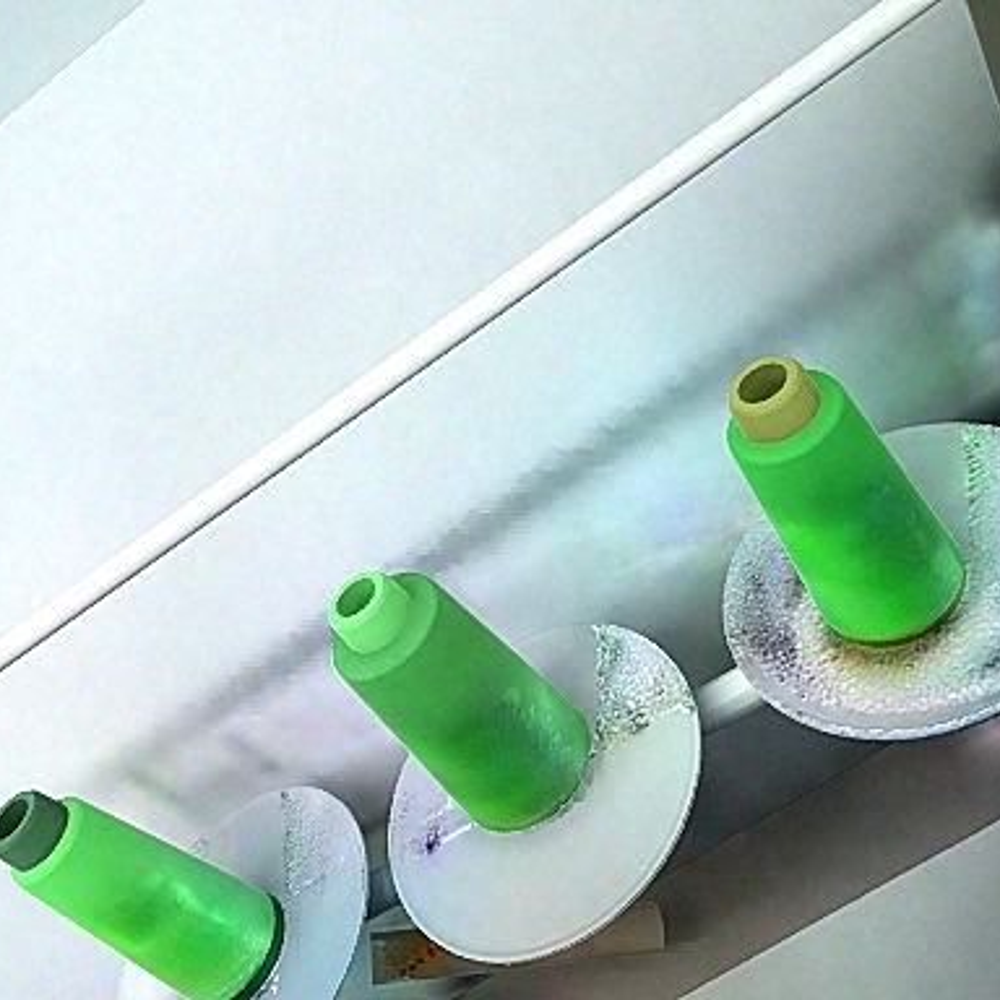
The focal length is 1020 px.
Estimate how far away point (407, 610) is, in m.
0.341
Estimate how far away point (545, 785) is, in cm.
37.5
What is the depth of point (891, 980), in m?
0.493
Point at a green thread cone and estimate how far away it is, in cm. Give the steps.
Pixel: (798, 430)
Endpoints: (778, 539), (896, 461)
Apparent size = √((896 − 778)² + (539 − 461)²) = 141 px
Physical size ≈ 4.4 cm
Distance from the camera = focal length × physical size / apparent size = 1020 × 4.4 / 141 = 31.8 cm
